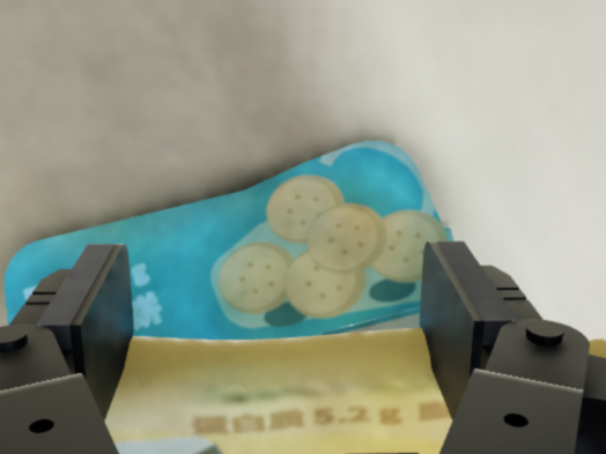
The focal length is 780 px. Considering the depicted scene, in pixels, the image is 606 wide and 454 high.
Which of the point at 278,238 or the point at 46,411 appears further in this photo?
the point at 278,238

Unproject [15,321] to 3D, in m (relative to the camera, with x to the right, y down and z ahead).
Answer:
(-0.046, 0.015, 0.124)

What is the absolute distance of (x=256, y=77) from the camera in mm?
201

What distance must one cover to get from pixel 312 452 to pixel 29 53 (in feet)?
0.396

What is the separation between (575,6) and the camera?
0.196 meters

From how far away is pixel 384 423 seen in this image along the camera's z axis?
0.146 meters

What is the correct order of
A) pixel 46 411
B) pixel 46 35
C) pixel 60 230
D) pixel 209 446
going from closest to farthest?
pixel 46 411, pixel 209 446, pixel 46 35, pixel 60 230

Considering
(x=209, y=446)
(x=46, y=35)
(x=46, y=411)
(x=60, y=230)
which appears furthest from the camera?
(x=60, y=230)

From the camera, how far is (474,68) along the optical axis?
20.2 centimetres

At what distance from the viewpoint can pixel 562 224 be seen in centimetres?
22.3

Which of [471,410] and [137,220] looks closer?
[471,410]

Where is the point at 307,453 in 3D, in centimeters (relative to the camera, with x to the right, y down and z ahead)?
(0.1, 4.3, 14.7)

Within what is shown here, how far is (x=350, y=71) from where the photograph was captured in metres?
0.201

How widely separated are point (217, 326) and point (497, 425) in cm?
12.2

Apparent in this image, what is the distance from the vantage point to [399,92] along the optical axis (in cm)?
20.4

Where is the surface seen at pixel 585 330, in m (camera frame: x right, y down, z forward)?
(0.086, 0.032, 0.240)

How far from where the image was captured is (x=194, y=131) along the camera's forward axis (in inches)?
8.12

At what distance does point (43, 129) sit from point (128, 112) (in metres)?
0.023

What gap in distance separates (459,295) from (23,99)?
0.427ft

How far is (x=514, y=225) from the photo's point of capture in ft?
0.732

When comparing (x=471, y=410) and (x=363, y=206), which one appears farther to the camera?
(x=363, y=206)

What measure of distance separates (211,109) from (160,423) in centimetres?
8.9
